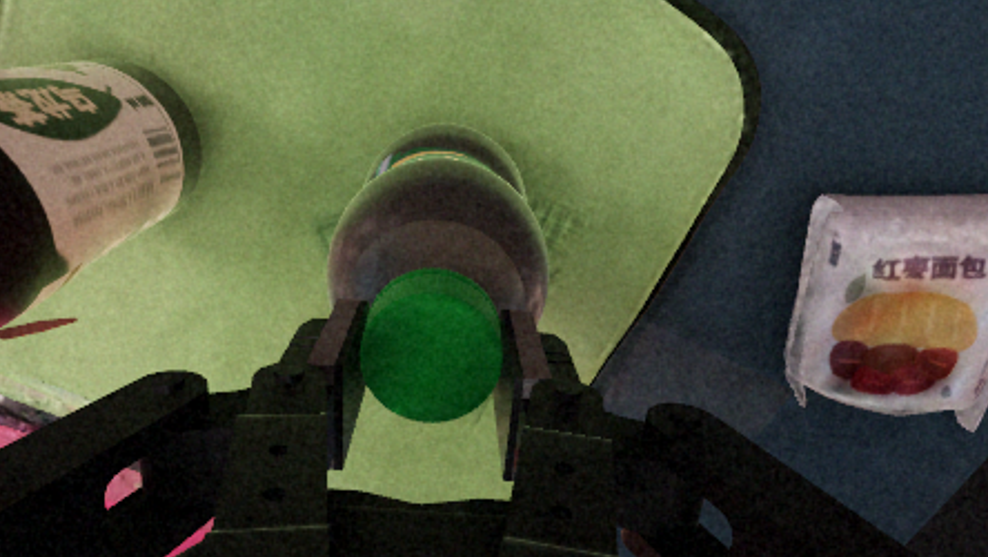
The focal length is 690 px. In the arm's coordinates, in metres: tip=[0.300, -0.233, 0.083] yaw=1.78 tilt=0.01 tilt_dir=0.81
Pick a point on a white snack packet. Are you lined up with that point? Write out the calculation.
White snack packet: at (937, 315)
Where the gripper would land: (441, 207)
Gap right in the image ≈ 0.210 m
Gap up in the image ≈ -0.029 m
Image right, in the arm's axes = (cos(yaw), sin(yaw)) = (cos(1.78), sin(1.78)) = (-0.208, 0.978)
Image up, in the arm's axes = (-sin(yaw), cos(yaw)) = (-0.978, -0.208)
Move = gap right * image right + gap up * image up = 0.210 * (-0.208, 0.978) + (-0.029) * (-0.978, -0.208) = (-0.015, 0.211) m
New position = tip + move = (0.300, -0.233) + (-0.015, 0.211) = (0.285, -0.022) m
Distance to move = sqrt((-0.015)^2 + 0.211^2) = 0.212 m
Lined up (within 0.02 m)? 0.212 >= 0.02, so no
